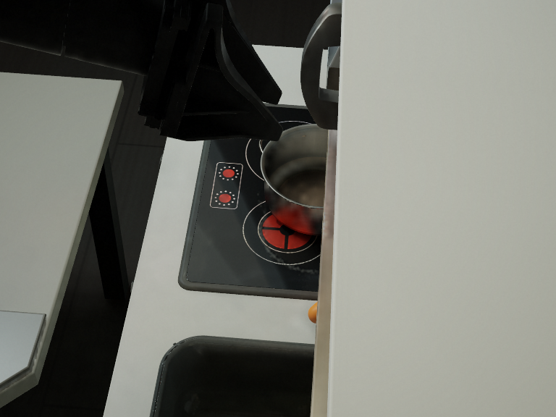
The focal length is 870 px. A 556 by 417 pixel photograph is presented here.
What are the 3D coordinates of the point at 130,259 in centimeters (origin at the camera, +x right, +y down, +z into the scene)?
(-26.5, 9.2, 157.0)

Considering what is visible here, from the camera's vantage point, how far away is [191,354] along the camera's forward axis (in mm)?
795

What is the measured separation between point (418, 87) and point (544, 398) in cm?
17.2

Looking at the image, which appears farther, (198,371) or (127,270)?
(127,270)

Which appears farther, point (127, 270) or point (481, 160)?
point (127, 270)

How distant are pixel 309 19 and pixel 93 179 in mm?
1105

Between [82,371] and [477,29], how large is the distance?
3.608 ft

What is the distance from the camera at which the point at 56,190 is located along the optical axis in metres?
1.085

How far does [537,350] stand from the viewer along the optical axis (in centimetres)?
32.4

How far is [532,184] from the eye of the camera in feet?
1.253

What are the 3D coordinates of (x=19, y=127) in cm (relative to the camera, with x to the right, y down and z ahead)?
(-34.3, -10.7, 115.9)

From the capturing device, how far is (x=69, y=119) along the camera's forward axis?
117.3 cm

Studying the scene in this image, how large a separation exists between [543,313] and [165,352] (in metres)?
0.504

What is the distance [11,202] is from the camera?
42.05 inches

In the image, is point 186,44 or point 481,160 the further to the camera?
point 186,44

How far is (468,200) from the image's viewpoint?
14.73 inches

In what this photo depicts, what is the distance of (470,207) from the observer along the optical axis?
1.219ft

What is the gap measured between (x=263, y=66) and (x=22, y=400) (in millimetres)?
934

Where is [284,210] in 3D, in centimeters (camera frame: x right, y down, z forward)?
(0.6, 0.2, 86.5)

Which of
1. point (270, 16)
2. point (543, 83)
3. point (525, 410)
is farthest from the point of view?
point (270, 16)

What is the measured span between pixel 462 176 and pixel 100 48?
0.882ft

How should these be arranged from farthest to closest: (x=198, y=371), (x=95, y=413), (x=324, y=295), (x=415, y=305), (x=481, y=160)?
(x=95, y=413), (x=198, y=371), (x=324, y=295), (x=481, y=160), (x=415, y=305)

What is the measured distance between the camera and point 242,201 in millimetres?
912
